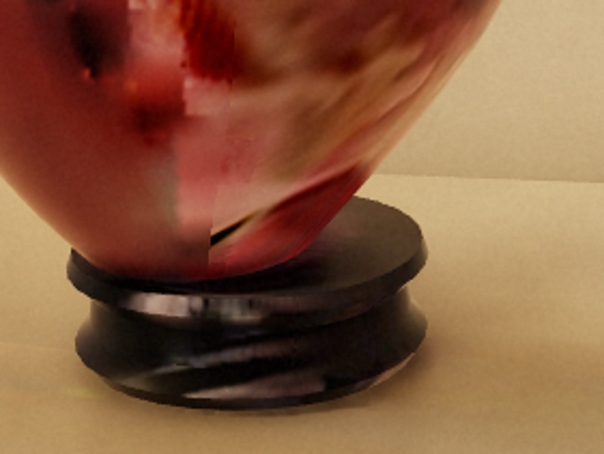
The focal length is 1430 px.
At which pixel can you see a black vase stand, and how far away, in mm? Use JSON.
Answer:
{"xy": [222, 330], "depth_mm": 482}

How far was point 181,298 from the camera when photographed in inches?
18.77

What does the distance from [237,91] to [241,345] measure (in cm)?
10.8

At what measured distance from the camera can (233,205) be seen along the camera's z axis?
45.7 centimetres

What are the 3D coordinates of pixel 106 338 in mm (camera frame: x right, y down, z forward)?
(-69, 40, 511)

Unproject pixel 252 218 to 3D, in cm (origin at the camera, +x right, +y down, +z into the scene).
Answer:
(-1.6, -0.3, 46.7)

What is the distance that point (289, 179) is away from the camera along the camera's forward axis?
455 millimetres

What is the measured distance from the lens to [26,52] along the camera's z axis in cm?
41.3

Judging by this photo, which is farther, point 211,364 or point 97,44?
point 211,364

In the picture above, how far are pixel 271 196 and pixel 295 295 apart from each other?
37mm

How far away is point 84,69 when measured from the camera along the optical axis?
40.9 cm

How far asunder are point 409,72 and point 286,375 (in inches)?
4.56

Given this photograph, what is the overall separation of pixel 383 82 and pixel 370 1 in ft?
0.11

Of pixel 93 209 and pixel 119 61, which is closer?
pixel 119 61

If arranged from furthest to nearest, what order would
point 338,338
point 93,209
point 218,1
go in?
point 338,338 → point 93,209 → point 218,1

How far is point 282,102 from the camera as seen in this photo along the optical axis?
0.42 meters

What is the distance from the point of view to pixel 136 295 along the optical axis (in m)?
0.48

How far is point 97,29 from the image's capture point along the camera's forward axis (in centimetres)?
40.0
